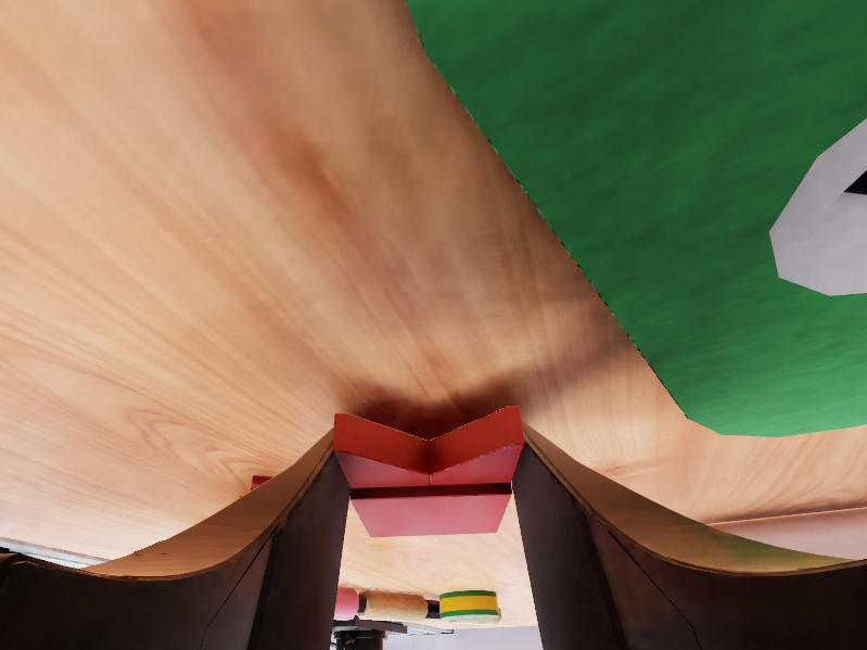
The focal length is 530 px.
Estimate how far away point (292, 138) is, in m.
0.069
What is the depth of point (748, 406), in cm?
11.2
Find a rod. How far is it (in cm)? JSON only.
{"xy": [406, 608], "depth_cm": 46.5}
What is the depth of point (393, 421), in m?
0.148
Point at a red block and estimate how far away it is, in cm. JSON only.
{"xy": [475, 464], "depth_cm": 13.0}
